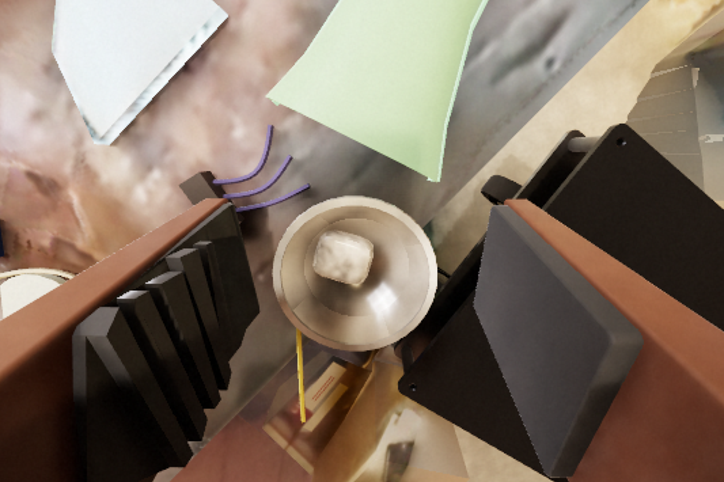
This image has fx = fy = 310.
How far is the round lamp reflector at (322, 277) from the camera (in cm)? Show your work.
Physical size: about 3.5 cm
Edges: (284, 233), (381, 347)
Size in the image = sqrt((381 - 284)^2 + (347 - 233)^2) = 150 px
Depth = focal length * physical size / size in the image = 310 * 3.5 / 150 = 7.2 cm
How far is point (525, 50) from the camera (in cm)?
7.0
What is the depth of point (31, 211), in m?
0.077
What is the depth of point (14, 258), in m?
0.080
